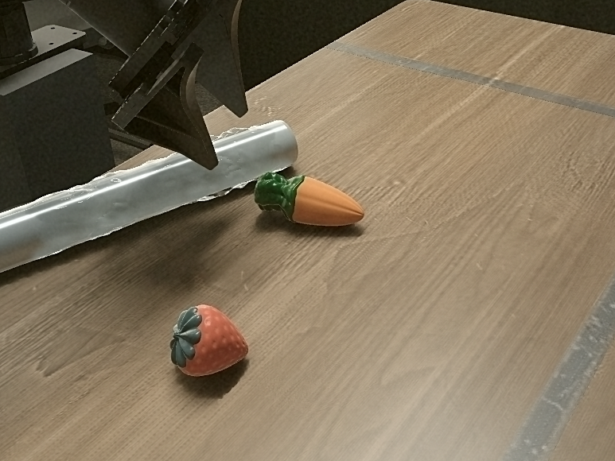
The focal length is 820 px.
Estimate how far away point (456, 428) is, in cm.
50.3
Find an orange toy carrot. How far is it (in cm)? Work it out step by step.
Position in the image: (301, 193)
Endpoints: (257, 182), (358, 221)
Span in the image = sqrt((358 - 257)**2 + (221 - 182)**2) = 108 px
Actual span ~ 9.0 cm
Distance = focal length * actual span / span in the image = 820 * 9.0 / 108 = 68.3 cm
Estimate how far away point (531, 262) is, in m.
0.64
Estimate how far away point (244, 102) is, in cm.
67.7
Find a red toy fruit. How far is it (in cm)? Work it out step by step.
Position in the image: (193, 339)
Endpoints: (171, 356), (234, 324)
Span in the image = sqrt((234 - 171)**2 + (356 - 324)**2) = 71 px
Actual span ~ 4.6 cm
Distance = focal length * actual span / span in the image = 820 * 4.6 / 71 = 53.1 cm
